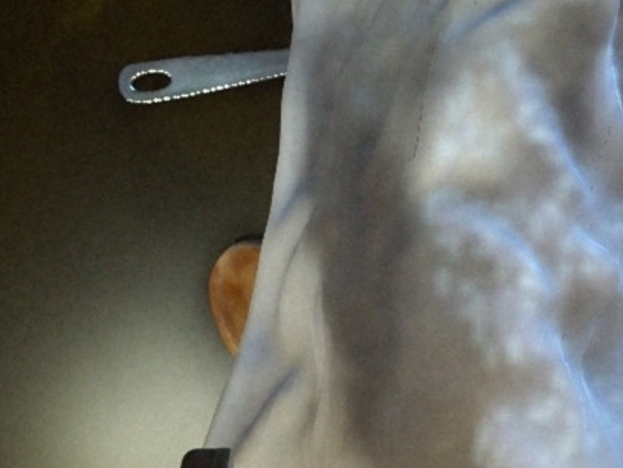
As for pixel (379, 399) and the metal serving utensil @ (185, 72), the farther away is the metal serving utensil @ (185, 72).
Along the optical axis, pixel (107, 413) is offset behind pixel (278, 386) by 8 inches.
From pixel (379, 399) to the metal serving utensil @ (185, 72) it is 12 inches.
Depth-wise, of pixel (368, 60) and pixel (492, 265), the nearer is pixel (492, 265).
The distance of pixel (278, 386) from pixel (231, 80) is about 9 inches.
